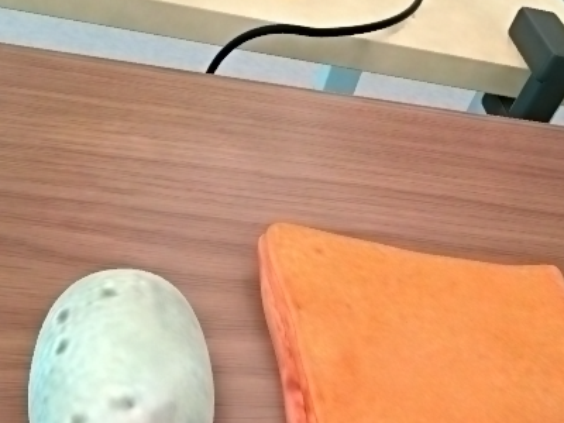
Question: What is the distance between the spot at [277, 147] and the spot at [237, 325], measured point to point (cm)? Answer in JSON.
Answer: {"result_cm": 9}

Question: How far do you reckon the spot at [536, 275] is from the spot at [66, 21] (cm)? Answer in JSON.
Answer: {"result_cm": 160}

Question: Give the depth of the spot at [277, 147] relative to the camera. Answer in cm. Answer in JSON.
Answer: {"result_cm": 28}

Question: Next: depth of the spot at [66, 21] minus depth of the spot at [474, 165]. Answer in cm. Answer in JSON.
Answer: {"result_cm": 136}

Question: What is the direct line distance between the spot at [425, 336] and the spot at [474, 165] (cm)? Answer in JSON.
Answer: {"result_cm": 12}

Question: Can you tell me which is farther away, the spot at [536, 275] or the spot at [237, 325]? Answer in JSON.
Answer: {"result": "spot at [536, 275]"}

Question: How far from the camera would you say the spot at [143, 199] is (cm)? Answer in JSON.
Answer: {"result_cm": 24}

